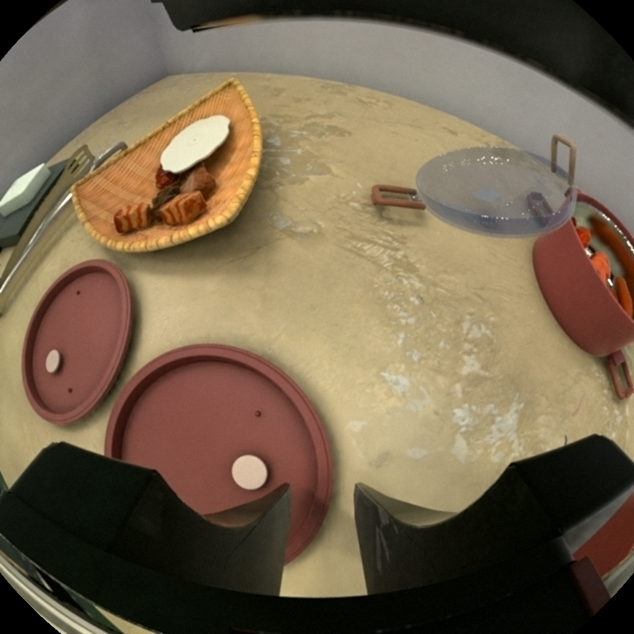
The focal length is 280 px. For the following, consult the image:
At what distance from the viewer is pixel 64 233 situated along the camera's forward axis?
226 mm

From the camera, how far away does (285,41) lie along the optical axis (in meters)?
0.318

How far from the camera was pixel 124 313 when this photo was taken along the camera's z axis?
0.550 feet

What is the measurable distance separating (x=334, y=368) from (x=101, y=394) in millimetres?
157

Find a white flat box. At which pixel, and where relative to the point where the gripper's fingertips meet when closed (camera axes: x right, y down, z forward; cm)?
(36, 176), offset (-41.7, -28.1, 11.1)

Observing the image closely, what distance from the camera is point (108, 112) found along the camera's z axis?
39.7 centimetres

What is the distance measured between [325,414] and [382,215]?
161 mm

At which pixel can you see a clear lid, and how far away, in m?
(537, 198), 0.167 m

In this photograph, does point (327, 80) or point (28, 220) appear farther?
point (327, 80)

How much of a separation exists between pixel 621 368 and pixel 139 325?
1.420 ft

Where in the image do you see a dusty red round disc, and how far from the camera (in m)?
(66, 322), 0.176 m

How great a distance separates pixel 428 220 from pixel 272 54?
1.507 ft

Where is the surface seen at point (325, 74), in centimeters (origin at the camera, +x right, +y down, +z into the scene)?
(1.4, -41.8, 35.7)

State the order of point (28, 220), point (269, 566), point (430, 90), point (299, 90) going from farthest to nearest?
point (299, 90) > point (430, 90) > point (28, 220) > point (269, 566)

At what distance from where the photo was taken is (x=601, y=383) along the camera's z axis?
15.1 cm

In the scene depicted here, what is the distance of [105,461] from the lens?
0.88 inches

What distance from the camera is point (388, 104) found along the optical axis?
1.048ft

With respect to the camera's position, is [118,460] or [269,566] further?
[269,566]

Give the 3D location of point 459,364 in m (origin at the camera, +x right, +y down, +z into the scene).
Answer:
(0.093, 0.031, 0.165)

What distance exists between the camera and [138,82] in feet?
1.348
